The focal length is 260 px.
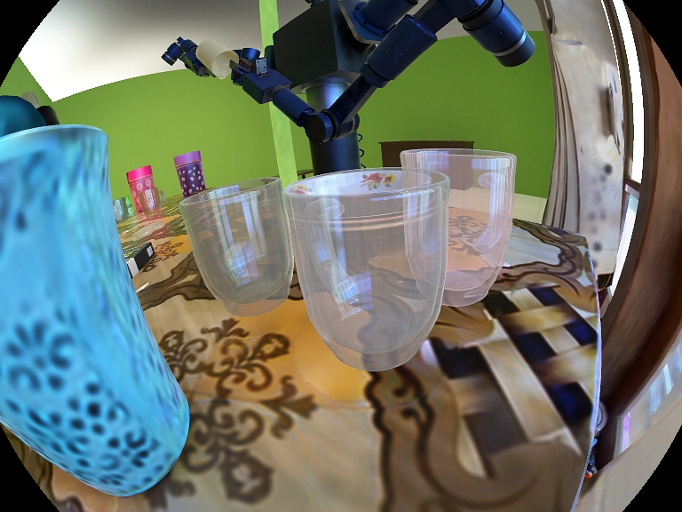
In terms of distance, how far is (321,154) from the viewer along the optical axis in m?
0.749

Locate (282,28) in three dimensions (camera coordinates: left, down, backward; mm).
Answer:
(190, -746, -614)

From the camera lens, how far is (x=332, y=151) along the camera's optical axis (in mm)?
737

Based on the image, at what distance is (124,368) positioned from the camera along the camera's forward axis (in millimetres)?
63

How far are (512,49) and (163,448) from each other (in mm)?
515

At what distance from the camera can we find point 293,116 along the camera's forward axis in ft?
1.517

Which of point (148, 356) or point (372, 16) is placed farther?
point (372, 16)

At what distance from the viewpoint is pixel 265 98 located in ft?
1.571

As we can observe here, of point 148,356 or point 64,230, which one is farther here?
point 148,356

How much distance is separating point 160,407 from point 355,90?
0.493 meters

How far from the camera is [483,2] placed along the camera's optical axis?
0.187 meters

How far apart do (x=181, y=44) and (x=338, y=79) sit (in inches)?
23.41

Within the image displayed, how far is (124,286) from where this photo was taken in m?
0.075

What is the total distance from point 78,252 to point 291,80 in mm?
851

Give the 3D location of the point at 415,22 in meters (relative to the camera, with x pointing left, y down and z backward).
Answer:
(-0.103, -0.324, -0.252)

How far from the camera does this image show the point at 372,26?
475 millimetres

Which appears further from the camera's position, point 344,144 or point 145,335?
point 344,144
